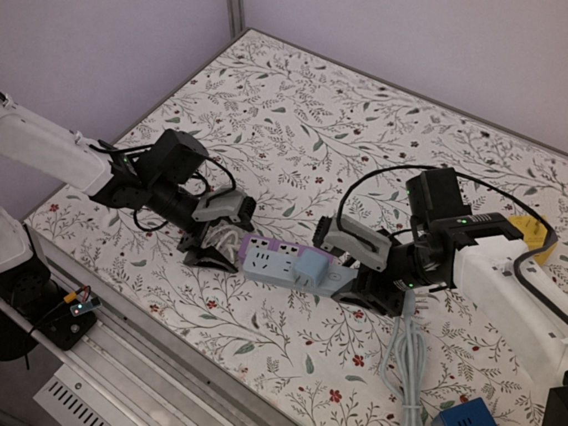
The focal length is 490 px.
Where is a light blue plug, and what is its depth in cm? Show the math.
Location: (313, 260)
Opposite edges: (301, 282), (319, 253)
Span in the image = √((319 − 301)² + (282 − 253)²) = 34 px
True span ≈ 4.8 cm
Distance = focal length × true span ÷ span in the image = 490 × 4.8 ÷ 34 = 69.2 cm
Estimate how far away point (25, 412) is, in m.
1.437
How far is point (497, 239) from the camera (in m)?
0.461
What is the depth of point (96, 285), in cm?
83.7
